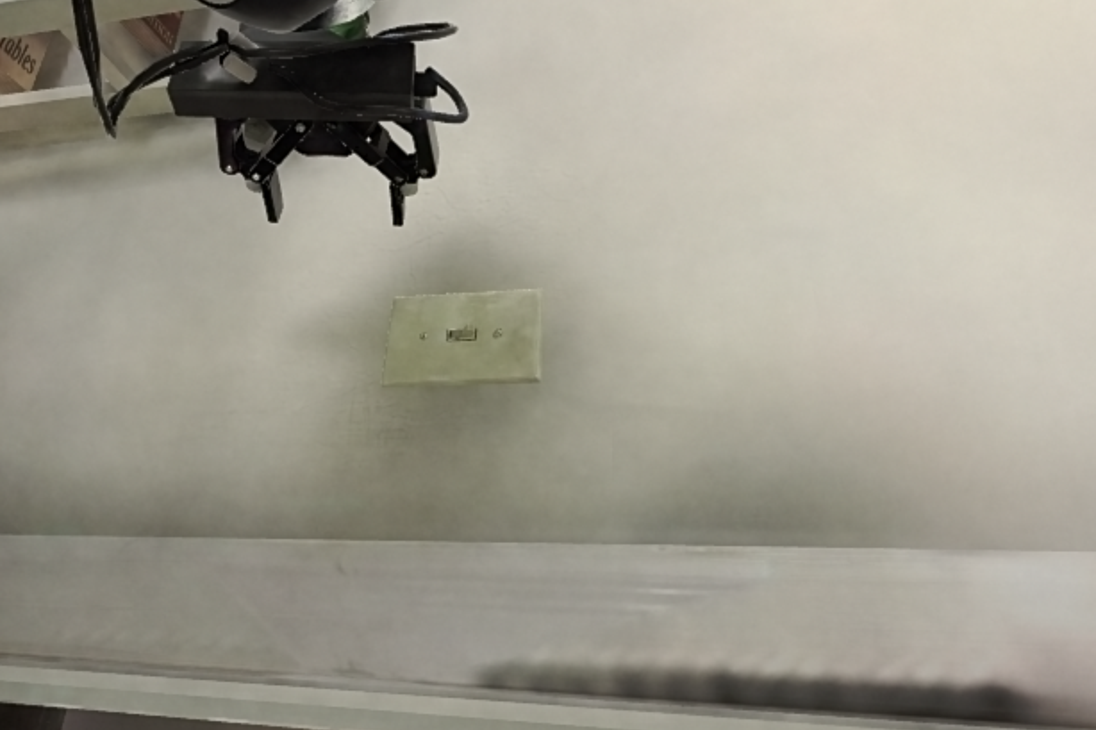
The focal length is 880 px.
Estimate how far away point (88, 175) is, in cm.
93.2
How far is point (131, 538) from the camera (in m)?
0.66
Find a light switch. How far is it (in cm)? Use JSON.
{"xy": [509, 357], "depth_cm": 66.3}
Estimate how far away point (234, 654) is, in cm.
58.9
